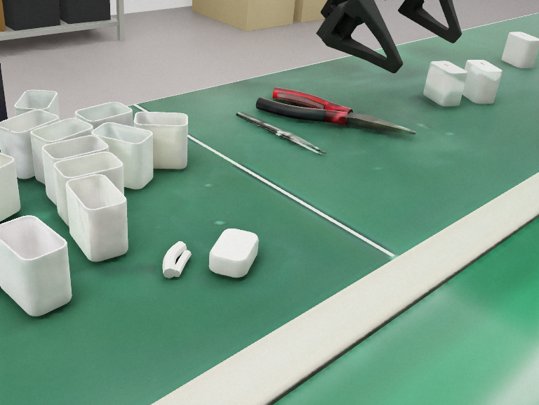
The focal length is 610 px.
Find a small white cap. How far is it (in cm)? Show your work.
Pixel: (224, 256)
Endpoints: (212, 248), (255, 258)
Apparent size = √((255 - 212)² + (258 - 248)²) = 44 px
True size ≈ 3.2 cm
Depth = focal length · true size / apparent size = 610 · 3.2 / 44 = 44.4 cm
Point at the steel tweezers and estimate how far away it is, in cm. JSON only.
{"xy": [303, 143], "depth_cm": 60.6}
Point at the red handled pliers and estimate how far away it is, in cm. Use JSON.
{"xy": [324, 107], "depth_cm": 68.0}
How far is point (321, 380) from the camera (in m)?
0.343
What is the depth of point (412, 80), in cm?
82.0
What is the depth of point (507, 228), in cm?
49.8
